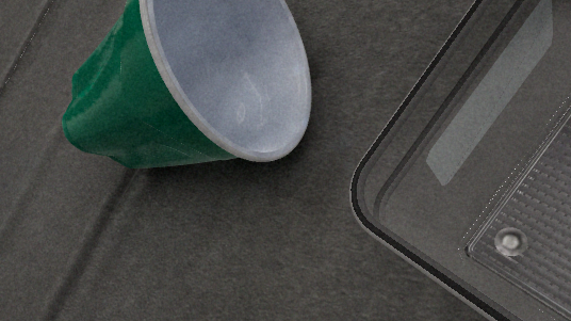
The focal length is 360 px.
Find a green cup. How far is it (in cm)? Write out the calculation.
Location: (193, 37)
Edges: (84, 61), (307, 61)
Size in pixels = 307 - 84 = 223 px
Real size ≈ 11.9 cm
Depth = focal length · real size / size in pixels = 360 · 11.9 / 223 = 19.2 cm
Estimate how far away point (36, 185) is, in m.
0.30
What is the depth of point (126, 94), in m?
0.15
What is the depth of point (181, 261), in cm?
21.2
